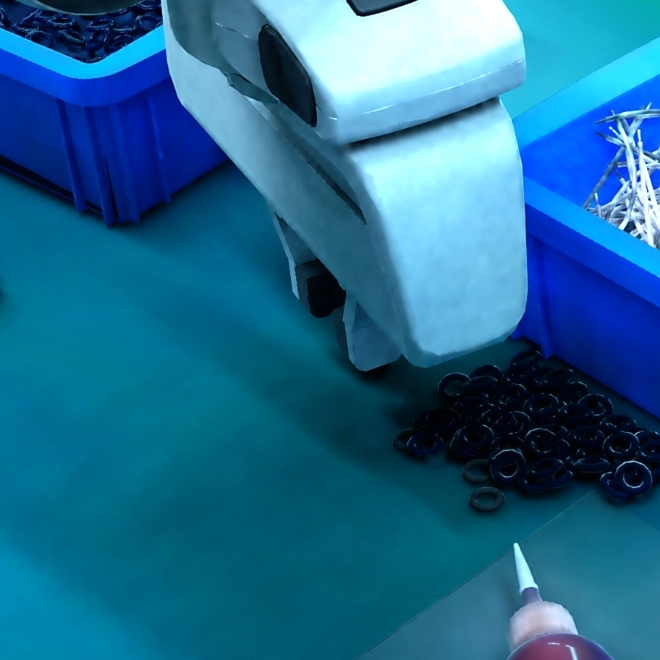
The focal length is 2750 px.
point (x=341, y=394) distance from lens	36 in
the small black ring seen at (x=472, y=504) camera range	34 in
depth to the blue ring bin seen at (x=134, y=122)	40 in
